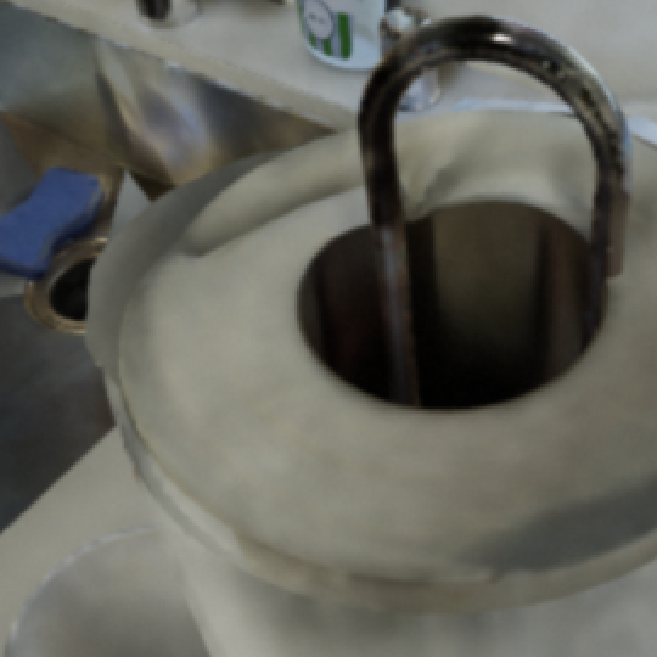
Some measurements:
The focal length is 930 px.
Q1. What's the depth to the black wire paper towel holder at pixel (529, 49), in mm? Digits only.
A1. 112

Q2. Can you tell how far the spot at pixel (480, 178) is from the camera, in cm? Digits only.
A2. 15.2

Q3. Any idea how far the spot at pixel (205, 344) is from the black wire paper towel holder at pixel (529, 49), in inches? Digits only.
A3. 2.2

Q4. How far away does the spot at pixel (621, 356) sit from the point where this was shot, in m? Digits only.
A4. 0.120

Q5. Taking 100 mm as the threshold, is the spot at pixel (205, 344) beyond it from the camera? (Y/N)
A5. Y

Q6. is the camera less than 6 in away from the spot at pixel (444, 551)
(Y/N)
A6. Y

